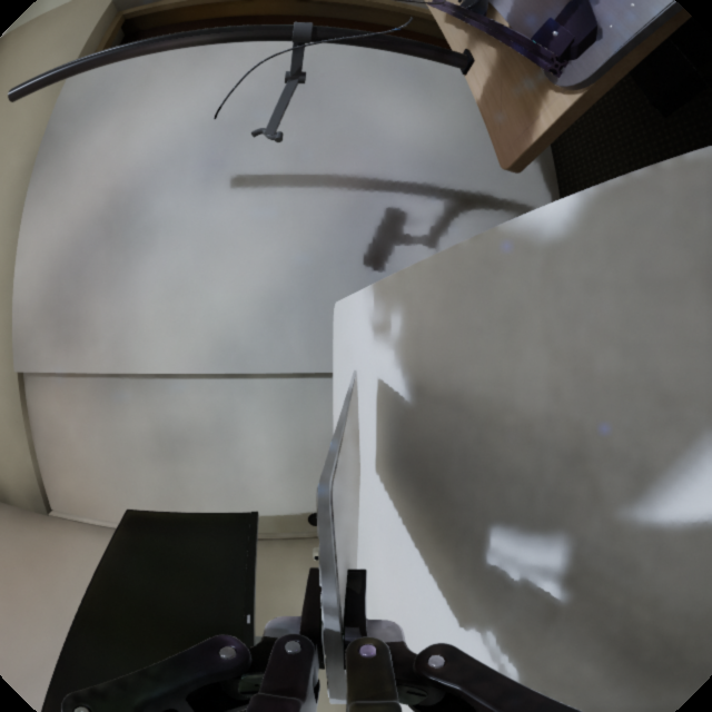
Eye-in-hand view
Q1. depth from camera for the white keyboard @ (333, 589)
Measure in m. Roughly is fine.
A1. 0.08 metres.

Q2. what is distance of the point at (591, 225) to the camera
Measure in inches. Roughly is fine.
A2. Looks like 3 inches.

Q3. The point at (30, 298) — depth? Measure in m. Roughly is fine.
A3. It's about 0.71 metres away.

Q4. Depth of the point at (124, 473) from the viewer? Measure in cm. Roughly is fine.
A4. 87 centimetres or so.

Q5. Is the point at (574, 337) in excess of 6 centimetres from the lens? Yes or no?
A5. Yes

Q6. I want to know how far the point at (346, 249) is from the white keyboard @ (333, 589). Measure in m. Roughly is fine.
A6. ~0.91 metres

